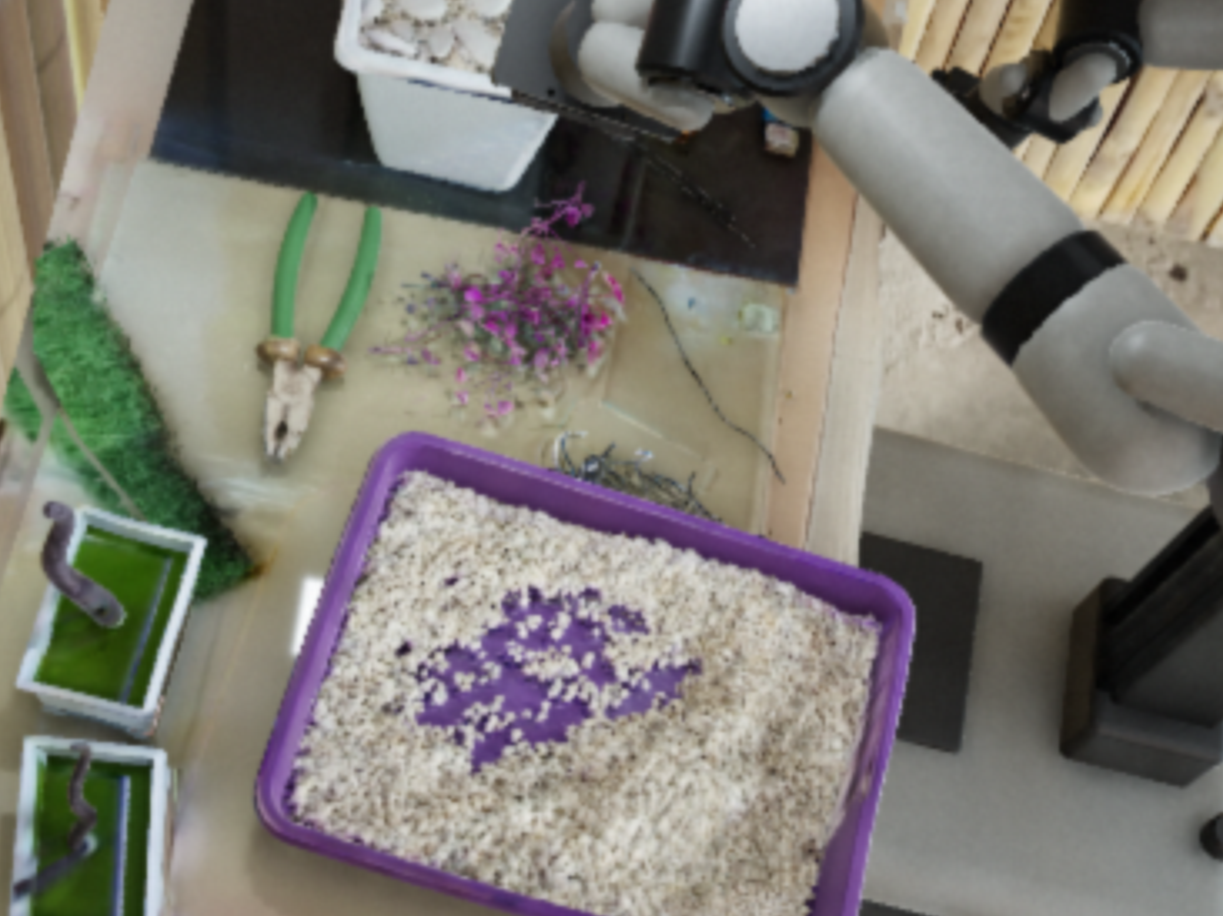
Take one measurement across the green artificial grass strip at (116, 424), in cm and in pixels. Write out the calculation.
True span: about 4.8 cm
Edge pixels: (84, 442), (156, 402)
Span in pixels = sqrt((156 - 84)^2 + (442 - 402)^2) = 82 px
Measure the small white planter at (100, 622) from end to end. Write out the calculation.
True span: about 10.8 cm
Edge pixels: (75, 715), (129, 518)
Span in pixels = sqrt((129 - 75)^2 + (715 - 518)^2) = 204 px
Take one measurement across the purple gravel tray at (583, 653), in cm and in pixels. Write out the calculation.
True span: about 32.1 cm
Edge pixels: (307, 622), (878, 801)
Span in pixels = sqrt((878 - 307)^2 + (801 - 622)^2) = 598 px
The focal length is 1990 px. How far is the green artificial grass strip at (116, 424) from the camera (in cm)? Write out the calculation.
Depth = focal length * true span / span in pixels = 1990 * 4.8 / 82 = 116.5 cm
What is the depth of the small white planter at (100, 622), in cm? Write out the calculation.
Depth = focal length * true span / span in pixels = 1990 * 10.8 / 204 = 105.4 cm
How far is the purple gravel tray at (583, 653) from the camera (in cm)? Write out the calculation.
Depth = focal length * true span / span in pixels = 1990 * 32.1 / 598 = 106.8 cm
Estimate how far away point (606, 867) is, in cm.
106.1
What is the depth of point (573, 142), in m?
1.273
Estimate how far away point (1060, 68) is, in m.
1.432
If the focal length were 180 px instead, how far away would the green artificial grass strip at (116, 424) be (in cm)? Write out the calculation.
Depth = focal length * true span / span in pixels = 180 * 4.8 / 82 = 10.5 cm
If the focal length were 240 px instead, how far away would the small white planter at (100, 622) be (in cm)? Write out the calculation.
Depth = focal length * true span / span in pixels = 240 * 10.8 / 204 = 12.7 cm
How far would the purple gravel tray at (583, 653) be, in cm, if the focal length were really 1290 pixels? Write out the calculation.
Depth = focal length * true span / span in pixels = 1290 * 32.1 / 598 = 69.2 cm
